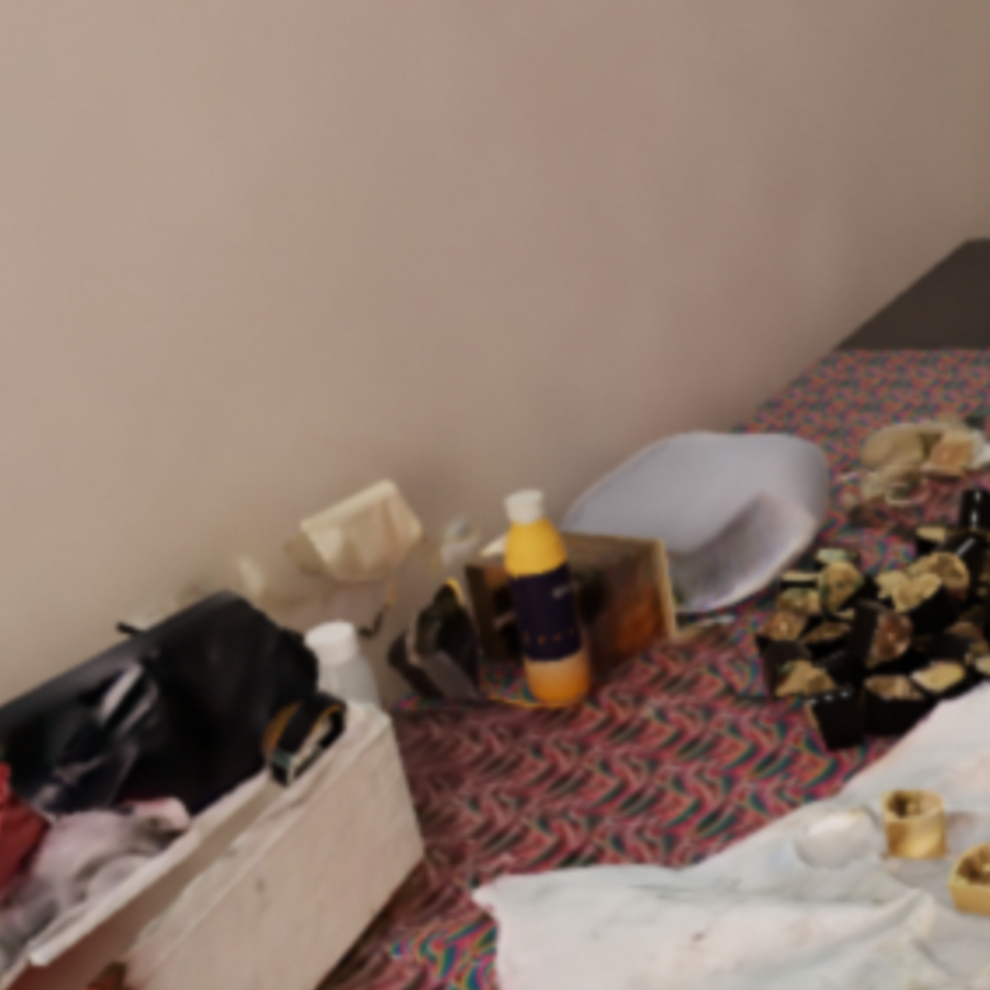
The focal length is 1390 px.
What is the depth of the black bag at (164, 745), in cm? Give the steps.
Physical size ≈ 16.8 cm
Edge pixels: (112, 647), (210, 832)
Size in the image = √((210 - 112)² + (832 - 647)²) = 209 px
Distance from the camera = focal length · physical size / size in the image = 1390 · 16.8 / 209 = 111.7 cm
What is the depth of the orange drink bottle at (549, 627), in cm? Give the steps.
Physical size ≈ 19.5 cm
Edge pixels: (528, 521), (563, 699)
Size in the image = √((563 - 528)² + (699 - 521)²) = 181 px
Distance from the camera = focal length · physical size / size in the image = 1390 · 19.5 / 181 = 149.8 cm
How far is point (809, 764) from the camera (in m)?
1.259
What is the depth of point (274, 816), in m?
1.077
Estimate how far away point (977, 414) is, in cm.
190.9
